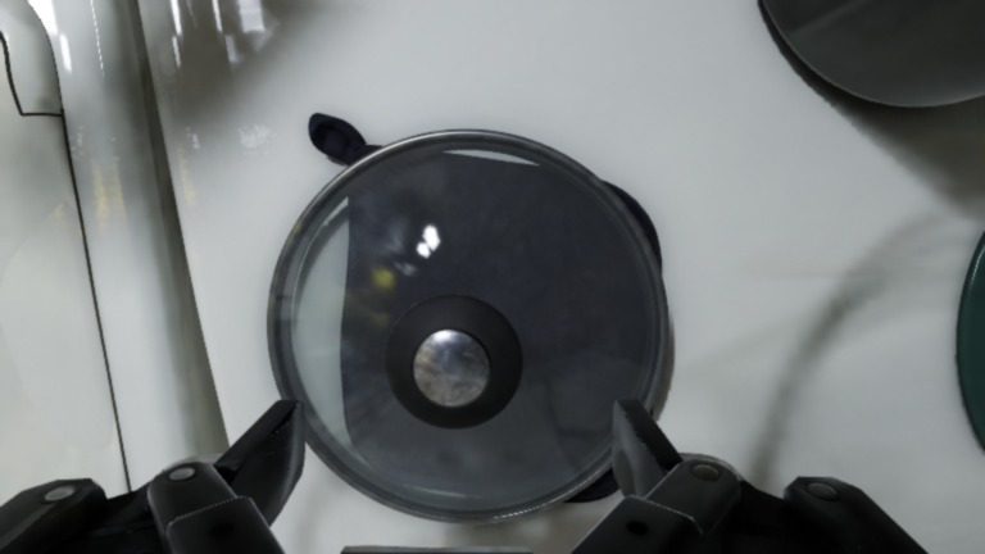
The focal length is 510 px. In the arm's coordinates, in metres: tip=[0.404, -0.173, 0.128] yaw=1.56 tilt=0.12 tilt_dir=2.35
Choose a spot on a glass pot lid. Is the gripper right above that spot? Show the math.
Glass pot lid: at (431, 317)
Spot straight below the gripper: (461, 382)
Error right in the image ≈ -0.011 m
Error up in the image ≈ 0.024 m
Image right, in the arm's axes = (cos(yaw), sin(yaw)) = (cos(1.56), sin(1.56)) = (0.011, 1.000)
Image up, in the arm's axes = (-sin(yaw), cos(yaw)) = (-1.000, 0.011)
Move = error right × image right + error up × image up = -0.011 × (0.011, 1.000) + 0.024 × (-1.000, 0.011) = (-0.024, -0.011) m
Target = tip + move = (0.404, -0.173) + (-0.024, -0.011) = (0.380, -0.184) m
Length of the move = √((-0.024)² + (-0.011)²) = 0.026 m
Lined up (within 0.02 m)? 0.026 ≥ 0.02, so no
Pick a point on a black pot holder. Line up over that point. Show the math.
Black pot holder: at (345, 136)
Spot straight below the gripper: (461, 382)
Error right in the image ≈ -0.053 m
Error up in the image ≈ 0.102 m
Image right, in the arm's axes = (cos(yaw), sin(yaw)) = (cos(1.56), sin(1.56)) = (0.011, 1.000)
Image up, in the arm's axes = (-sin(yaw), cos(yaw)) = (-1.000, 0.011)
Move = error right × image right + error up × image up = -0.053 × (0.011, 1.000) + 0.102 × (-1.000, 0.011) = (-0.103, -0.052) m
Target = tip + move = (0.404, -0.173) + (-0.103, -0.052) = (0.301, -0.225) m
Length of the move = √((-0.103)² + (-0.052)²) = 0.115 m
Already lined up (within 0.02 m)? 0.115 ≥ 0.02, so no
